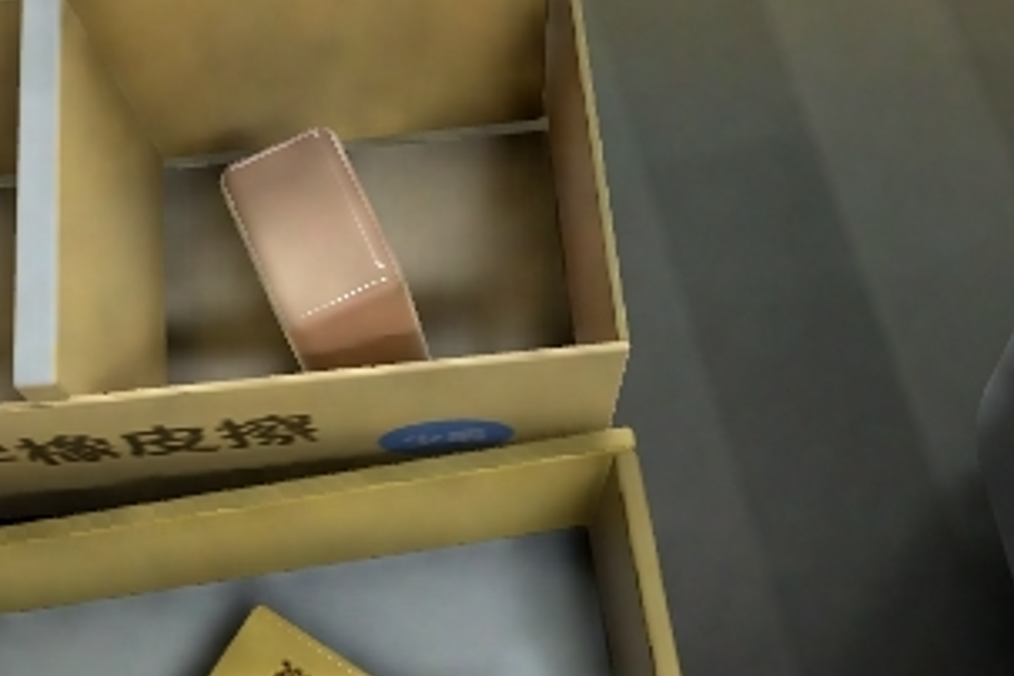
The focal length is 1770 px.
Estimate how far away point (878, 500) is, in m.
0.73
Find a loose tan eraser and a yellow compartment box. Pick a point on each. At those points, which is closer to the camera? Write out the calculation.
Loose tan eraser: pixel (289, 199), depth ≈ 21.5 cm
Yellow compartment box: pixel (115, 85), depth ≈ 24.9 cm
Compare the depths: 21.5 < 24.9
Closer to the camera: loose tan eraser
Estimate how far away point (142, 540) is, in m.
0.23
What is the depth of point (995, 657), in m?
0.70
